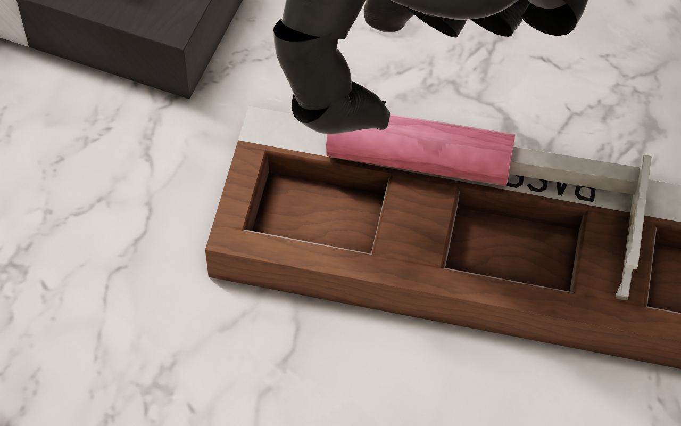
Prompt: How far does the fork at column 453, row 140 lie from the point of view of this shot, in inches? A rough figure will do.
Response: I'd estimate 22 in.

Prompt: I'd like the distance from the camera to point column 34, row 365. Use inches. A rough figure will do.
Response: 22 in from the camera.

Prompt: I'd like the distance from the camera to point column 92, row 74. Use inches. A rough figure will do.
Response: Somewhere near 25 in.

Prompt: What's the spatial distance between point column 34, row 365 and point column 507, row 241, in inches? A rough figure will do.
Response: It's about 7 in.

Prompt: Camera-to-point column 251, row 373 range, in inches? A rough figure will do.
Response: It's 22 in away.

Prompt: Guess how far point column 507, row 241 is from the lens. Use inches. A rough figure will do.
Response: Depth: 23 in.

